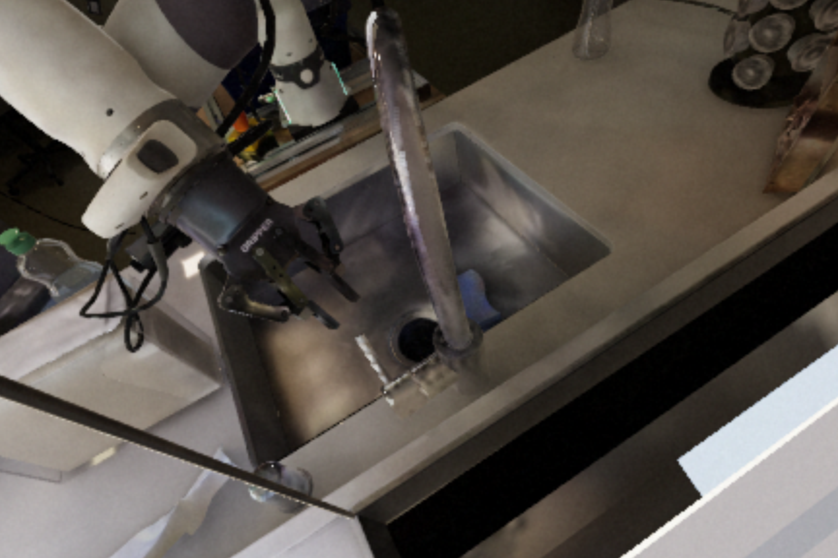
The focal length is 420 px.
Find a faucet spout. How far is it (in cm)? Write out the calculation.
Location: (454, 330)
Opposite edges: (376, 7), (454, 350)
Size in pixels = sqrt((454 - 376)^2 + (350 - 7)^2) = 352 px
Actual size ≈ 29.6 cm
Distance = focal length * actual size / size in pixels = 420 * 29.6 / 352 = 35.3 cm
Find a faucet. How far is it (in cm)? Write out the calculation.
Location: (447, 365)
Opposite edges: (413, 367), (486, 353)
Size in pixels = sqrt((486 - 413)^2 + (367 - 353)^2) = 74 px
Actual size ≈ 8.0 cm
Distance = focal length * actual size / size in pixels = 420 * 8.0 / 74 = 45.4 cm
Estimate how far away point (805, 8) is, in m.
0.569
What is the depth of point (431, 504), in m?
0.662
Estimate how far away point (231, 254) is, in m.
0.354
